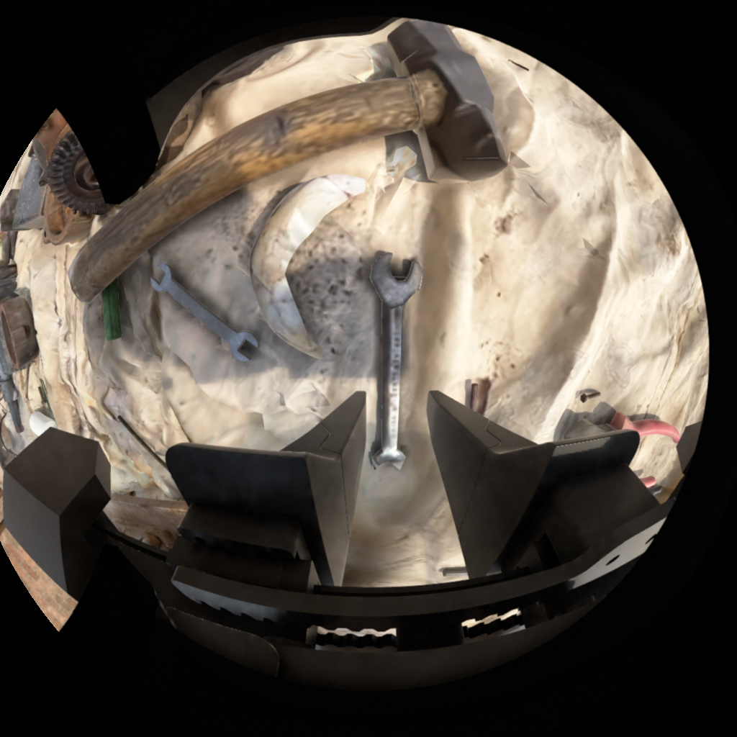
Estimate the left/right move needed to align the gripper with the green-handled screwdriver at (x=111, y=314). (Unit: meters)
0.201 m to the left
offset fingertips→the silver open-end wrench at (x=390, y=314), gripper frame, all three axes
(Unit: meters)
0.001 m to the left, then 0.028 m up, then 0.040 m forward
Along the gripper's pointing direction, would the hammer at (x=461, y=148) lie beyond a 0.03 m advance? Write 1 for yes and 0 for no.
0
